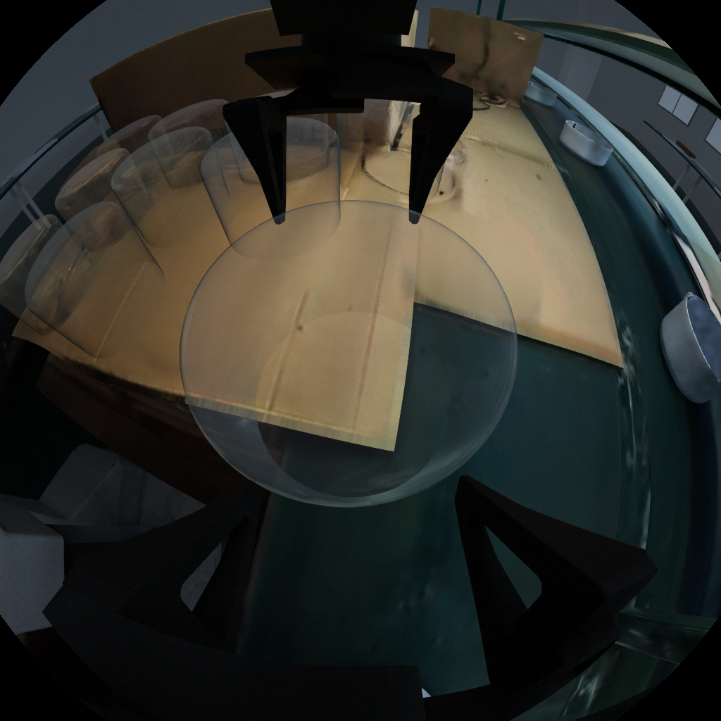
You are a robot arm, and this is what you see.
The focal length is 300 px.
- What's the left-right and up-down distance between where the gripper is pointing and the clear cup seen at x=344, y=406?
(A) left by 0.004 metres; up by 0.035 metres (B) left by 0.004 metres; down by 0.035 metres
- A
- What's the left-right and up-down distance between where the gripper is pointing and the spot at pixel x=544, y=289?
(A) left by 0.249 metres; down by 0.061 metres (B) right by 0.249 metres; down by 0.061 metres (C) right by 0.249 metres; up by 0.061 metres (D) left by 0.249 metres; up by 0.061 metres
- C
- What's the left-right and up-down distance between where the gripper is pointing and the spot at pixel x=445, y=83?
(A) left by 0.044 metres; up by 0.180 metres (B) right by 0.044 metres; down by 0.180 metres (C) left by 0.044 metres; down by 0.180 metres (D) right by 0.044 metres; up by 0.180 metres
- D
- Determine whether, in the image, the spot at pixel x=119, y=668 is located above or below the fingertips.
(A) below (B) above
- A
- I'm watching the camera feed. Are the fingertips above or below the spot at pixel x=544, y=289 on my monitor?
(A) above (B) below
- B
